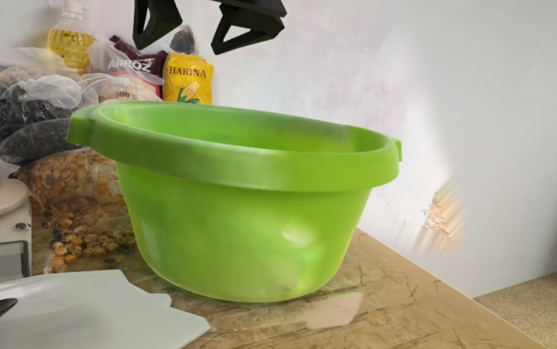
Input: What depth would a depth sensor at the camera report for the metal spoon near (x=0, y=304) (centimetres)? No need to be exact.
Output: approximately 19 centimeters
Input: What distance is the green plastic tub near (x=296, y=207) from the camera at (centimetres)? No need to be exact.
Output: approximately 23 centimeters
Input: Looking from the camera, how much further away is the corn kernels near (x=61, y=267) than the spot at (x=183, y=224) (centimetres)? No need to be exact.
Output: approximately 4 centimeters
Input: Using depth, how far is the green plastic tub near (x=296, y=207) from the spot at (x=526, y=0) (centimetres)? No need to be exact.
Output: approximately 167 centimeters
